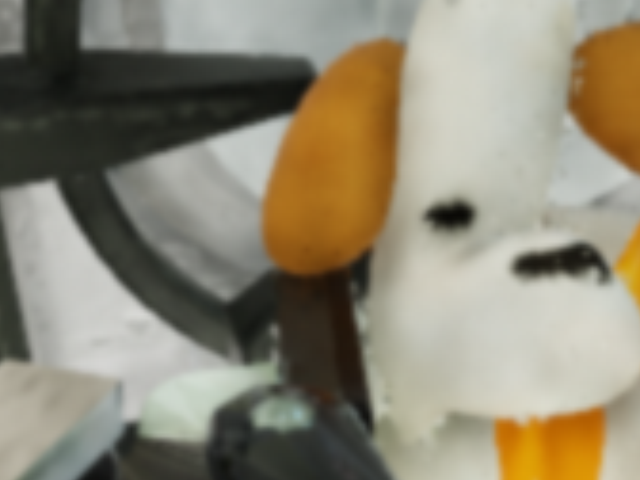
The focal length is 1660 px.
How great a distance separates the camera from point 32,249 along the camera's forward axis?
0.208 meters

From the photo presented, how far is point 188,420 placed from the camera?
135 millimetres

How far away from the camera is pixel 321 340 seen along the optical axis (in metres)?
0.144

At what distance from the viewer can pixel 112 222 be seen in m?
0.193

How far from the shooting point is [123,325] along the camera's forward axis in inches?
8.64

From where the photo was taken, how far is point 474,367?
14.7 centimetres

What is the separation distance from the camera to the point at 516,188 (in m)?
0.148

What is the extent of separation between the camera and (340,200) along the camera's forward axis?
0.147 m
